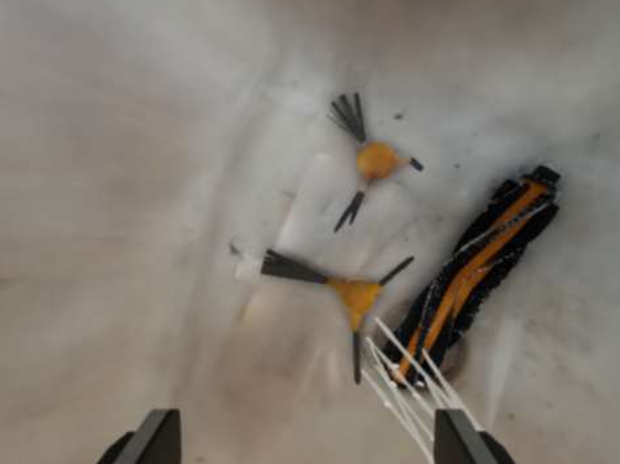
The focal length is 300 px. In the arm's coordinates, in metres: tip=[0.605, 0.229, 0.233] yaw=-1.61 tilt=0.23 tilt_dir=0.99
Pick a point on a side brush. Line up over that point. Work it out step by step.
Side brush: pixel (358, 298)
Where the gripper would land: (346, 300)
Error right in the picture ≈ 0.010 m
Error up in the picture ≈ 0.001 m
Picture right, in the arm's axes = (cos(yaw), sin(yaw)) = (cos(-1.61), sin(-1.61)) = (-0.039, -0.999)
Picture up, in the arm's axes = (-sin(yaw), cos(yaw)) = (0.999, -0.039)
Move = error right * picture right + error up * picture up = 0.010 * (-0.039, -0.999) + 0.001 * (0.999, -0.039) = (0.001, -0.010) m
Goal = tip + move = (0.605, 0.229) + (0.001, -0.010) = (0.606, 0.219) m
Distance to move = sqrt(0.001^2 + (-0.010)^2) = 0.010 m
Lined up to begin with (within 0.02 m)? 0.010 < 0.02, so yes
